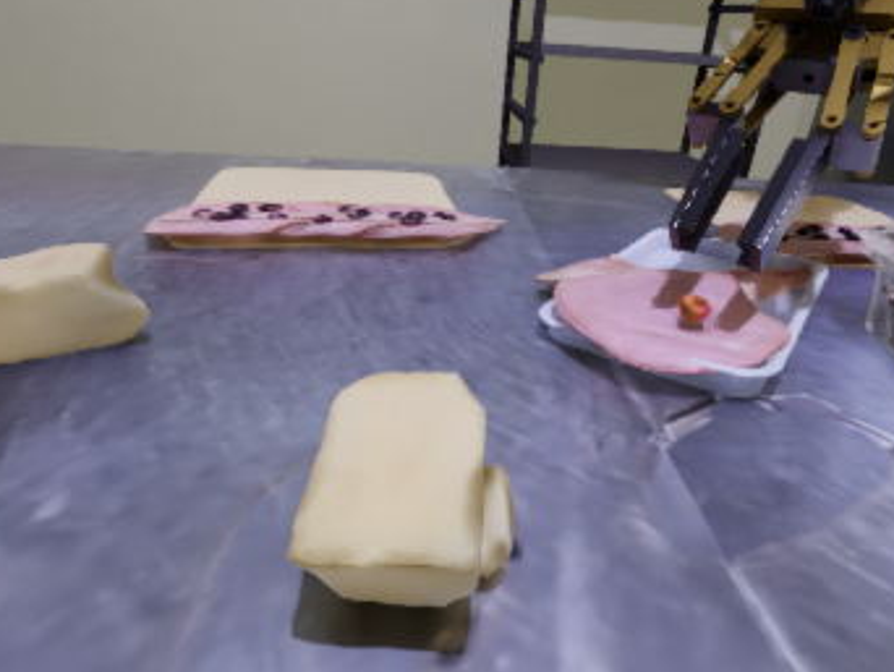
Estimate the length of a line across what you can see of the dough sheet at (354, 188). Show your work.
Real size ≈ 22.0 cm
Edge pixels: (206, 186), (444, 190)
Size in the image = √((444 − 206)² + (190 − 186)²) = 238 px
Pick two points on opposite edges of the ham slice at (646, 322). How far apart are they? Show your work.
Real size ≈ 11.8 cm
Edge pixels: (567, 322), (780, 322)
Size in the image = 780 − 567 = 213 px
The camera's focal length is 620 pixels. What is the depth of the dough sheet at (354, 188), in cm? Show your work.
Distance from the camera = focal length × real size / size in the image = 620 × 22.0 / 238 = 57.3 cm
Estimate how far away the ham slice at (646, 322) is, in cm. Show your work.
Distance from the camera = focal length × real size / size in the image = 620 × 11.8 / 213 = 34.3 cm
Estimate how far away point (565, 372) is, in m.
0.316
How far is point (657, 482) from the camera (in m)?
0.244
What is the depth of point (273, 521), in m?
0.213
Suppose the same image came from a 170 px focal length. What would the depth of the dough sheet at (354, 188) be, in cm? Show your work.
Distance from the camera = focal length × real size / size in the image = 170 × 22.0 / 238 = 15.7 cm
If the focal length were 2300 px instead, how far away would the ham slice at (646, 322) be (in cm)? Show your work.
Distance from the camera = focal length × real size / size in the image = 2300 × 11.8 / 213 = 127.4 cm
